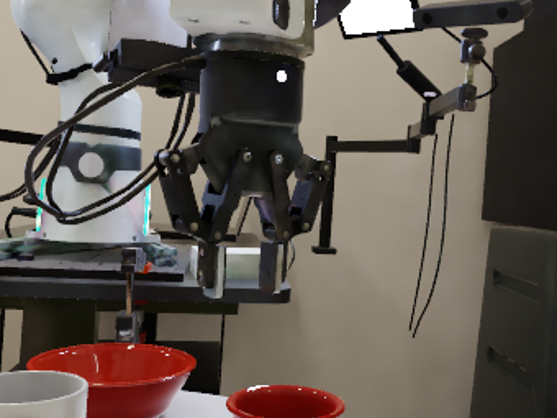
pixel 272,205 observed depth (meters): 0.50
d(pixel 272,205, pixel 418,300) (meters): 1.68
pixel 467,202 distance to camera (meters): 2.08
pixel 418,300 distance to camera (meters): 2.09
